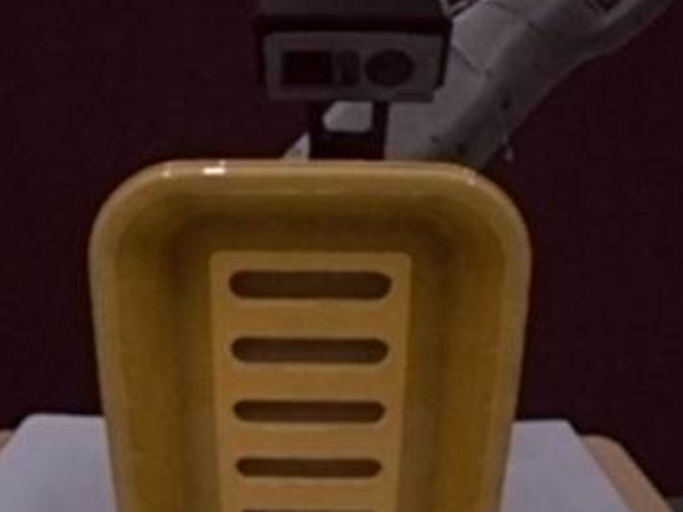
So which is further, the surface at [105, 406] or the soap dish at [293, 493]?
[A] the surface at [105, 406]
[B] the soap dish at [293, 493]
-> B
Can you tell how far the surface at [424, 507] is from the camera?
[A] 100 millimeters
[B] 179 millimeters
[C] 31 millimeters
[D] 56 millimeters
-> B
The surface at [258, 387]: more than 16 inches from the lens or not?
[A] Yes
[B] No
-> B
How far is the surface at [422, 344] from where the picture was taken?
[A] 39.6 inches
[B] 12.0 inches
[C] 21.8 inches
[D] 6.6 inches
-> D
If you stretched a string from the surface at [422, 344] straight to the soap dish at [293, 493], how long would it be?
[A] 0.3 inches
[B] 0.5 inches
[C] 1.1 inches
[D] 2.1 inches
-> D
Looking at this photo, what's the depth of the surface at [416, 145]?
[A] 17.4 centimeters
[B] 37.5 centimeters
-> B
